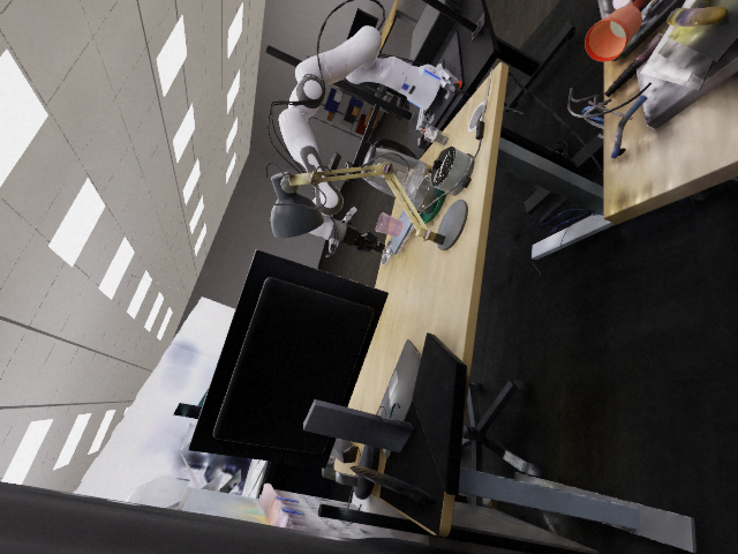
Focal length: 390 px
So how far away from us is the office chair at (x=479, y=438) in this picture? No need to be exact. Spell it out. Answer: one hundred seventy-four centimetres
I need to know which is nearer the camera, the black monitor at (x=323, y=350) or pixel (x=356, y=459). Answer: the black monitor at (x=323, y=350)
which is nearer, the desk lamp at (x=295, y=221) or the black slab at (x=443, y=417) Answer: the black slab
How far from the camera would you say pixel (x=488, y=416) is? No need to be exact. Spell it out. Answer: one hundred seventy-five centimetres
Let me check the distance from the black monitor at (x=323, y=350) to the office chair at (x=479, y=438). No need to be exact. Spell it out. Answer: one hundred twelve centimetres
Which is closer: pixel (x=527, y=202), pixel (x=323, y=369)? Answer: pixel (x=323, y=369)
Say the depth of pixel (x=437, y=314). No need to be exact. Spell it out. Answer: one hundred one centimetres
